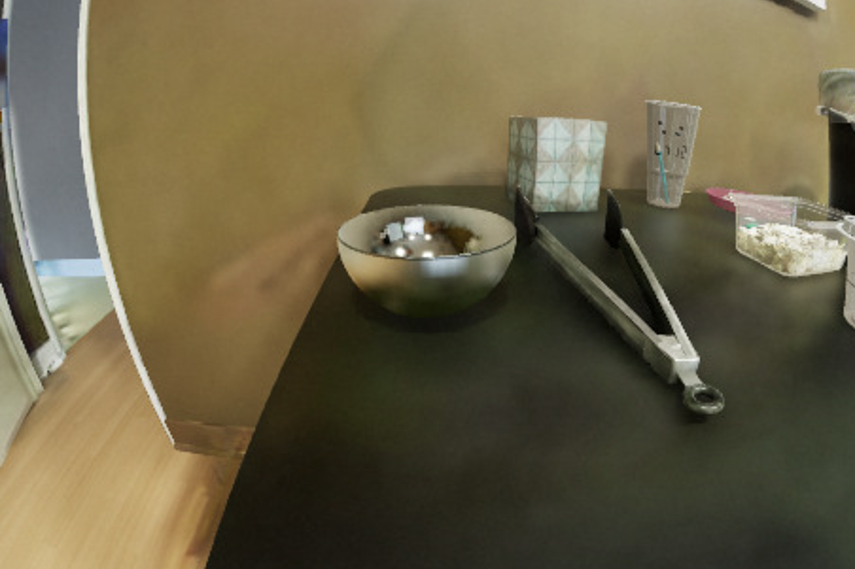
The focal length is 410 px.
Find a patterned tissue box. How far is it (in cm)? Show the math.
Position in the image: (549, 171)
Endpoints: (553, 211), (558, 117)
Size in the image = sqrt((558 - 553)^2 + (211 - 117)^2) = 94 px
Real size ≈ 13.2 cm
Depth = focal length * real size / size in the image = 410 * 13.2 / 94 = 57.6 cm
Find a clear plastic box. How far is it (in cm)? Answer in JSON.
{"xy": [785, 225], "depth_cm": 35.0}
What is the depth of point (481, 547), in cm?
12.2
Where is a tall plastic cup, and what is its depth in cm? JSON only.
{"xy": [676, 148], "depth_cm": 58.9}
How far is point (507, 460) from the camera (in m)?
0.164
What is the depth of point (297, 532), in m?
0.119
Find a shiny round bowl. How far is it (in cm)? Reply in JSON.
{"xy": [460, 265], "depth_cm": 22.8}
